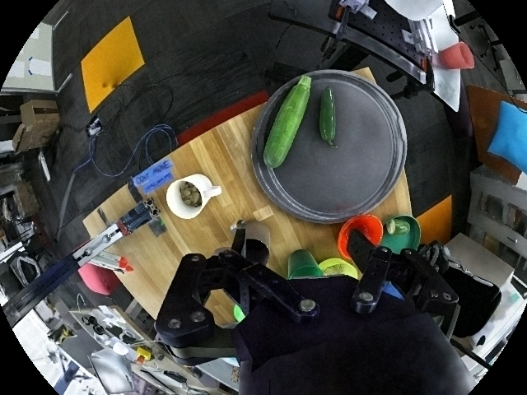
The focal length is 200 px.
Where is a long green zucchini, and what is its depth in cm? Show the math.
Position in the image: (284, 136)
Opposite edges: (276, 116), (298, 125)
Apparent size = sqrt((298 - 276)^2 + (125 - 116)^2) = 24 px
Physical size: about 4.3 cm
Depth = focal length * physical size / apparent size = 200 * 4.3 / 24 = 35.8 cm
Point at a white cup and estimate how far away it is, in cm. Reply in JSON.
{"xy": [202, 182], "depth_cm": 35.5}
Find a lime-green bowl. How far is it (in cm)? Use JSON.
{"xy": [349, 269], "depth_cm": 44.4}
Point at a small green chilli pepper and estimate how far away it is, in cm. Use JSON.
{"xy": [325, 132], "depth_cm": 34.6}
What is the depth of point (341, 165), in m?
0.39
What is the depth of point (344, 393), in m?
0.02
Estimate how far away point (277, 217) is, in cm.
42.5
